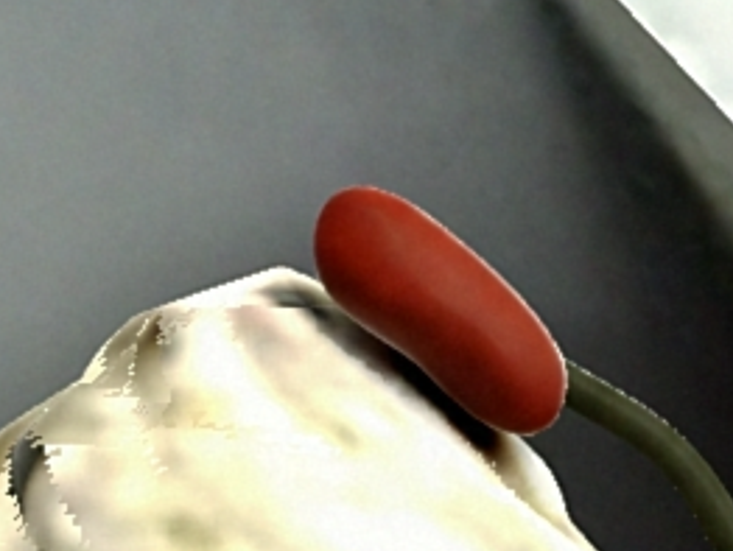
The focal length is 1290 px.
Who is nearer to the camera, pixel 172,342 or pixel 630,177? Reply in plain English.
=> That would be pixel 172,342.
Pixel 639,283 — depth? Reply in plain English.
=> Its depth is about 5.3 inches.
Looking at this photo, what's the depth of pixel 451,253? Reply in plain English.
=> Somewhere near 2.9 inches.
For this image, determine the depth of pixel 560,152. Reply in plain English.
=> That's 5.4 inches.
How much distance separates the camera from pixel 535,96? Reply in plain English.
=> About 5.5 inches from the camera.
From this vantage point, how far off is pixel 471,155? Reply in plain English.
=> Pixel 471,155 sits about 5.3 inches away.
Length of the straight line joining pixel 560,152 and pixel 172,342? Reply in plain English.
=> 2.8 inches
